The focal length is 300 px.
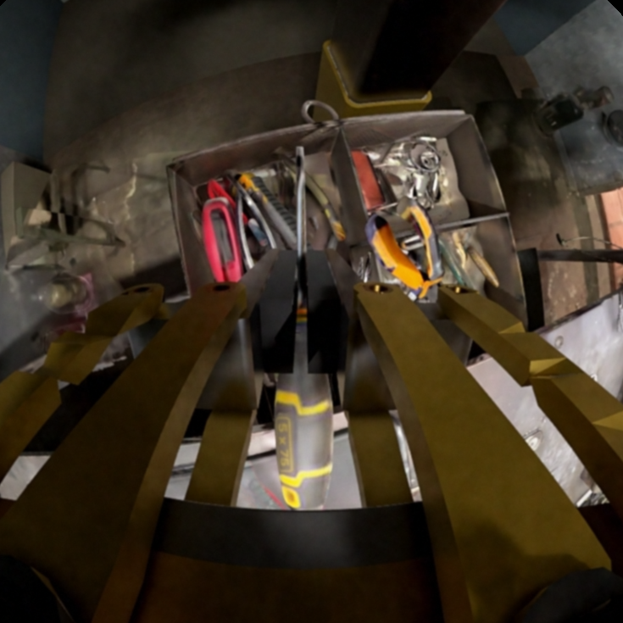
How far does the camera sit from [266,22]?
38.47 inches

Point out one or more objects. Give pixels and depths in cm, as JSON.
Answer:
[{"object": "orange pliers", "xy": [383, 249], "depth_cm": 22.3}]

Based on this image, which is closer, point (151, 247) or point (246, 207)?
point (246, 207)

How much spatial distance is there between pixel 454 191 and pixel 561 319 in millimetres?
181

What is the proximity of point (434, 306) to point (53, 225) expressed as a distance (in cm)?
114.3

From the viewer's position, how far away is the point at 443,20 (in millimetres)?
194

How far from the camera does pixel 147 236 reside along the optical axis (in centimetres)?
110.6

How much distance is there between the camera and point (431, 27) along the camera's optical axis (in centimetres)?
20.9

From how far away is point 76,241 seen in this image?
2.791 feet

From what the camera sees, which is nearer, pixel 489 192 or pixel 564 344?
pixel 564 344

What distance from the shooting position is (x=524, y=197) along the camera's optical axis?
1.175m

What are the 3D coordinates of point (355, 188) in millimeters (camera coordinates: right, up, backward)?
(37, 102, -233)

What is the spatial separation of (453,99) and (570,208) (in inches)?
35.37

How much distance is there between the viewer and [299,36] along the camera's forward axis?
3.293 feet

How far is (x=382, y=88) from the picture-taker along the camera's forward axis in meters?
0.354

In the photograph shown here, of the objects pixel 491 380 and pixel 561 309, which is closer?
pixel 491 380

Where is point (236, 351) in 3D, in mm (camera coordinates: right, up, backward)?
(-15, -8, -57)

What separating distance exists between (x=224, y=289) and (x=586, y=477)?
0.450m
